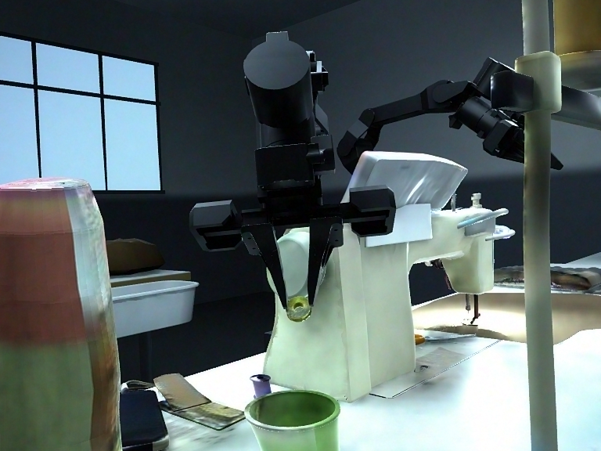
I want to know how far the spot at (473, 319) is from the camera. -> 97.4cm
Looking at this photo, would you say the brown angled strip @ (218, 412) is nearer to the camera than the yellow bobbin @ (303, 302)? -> No
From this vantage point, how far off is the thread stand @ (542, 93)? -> 35.6cm
